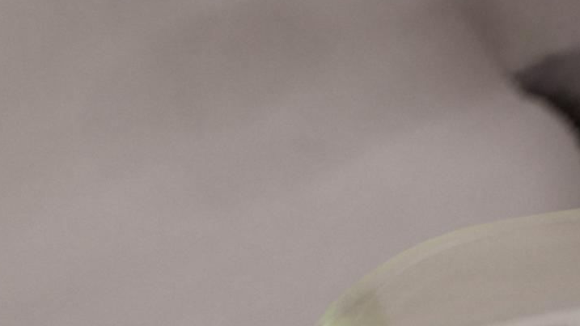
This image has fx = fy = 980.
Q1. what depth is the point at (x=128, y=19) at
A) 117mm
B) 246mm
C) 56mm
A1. B

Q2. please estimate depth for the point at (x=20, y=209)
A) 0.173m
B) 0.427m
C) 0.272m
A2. C

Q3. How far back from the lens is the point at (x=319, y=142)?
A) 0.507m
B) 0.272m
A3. B

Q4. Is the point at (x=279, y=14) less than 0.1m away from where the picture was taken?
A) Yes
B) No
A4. B

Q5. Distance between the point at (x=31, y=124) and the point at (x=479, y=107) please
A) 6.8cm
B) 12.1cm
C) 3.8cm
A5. B

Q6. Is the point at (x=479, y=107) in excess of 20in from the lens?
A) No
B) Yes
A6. A

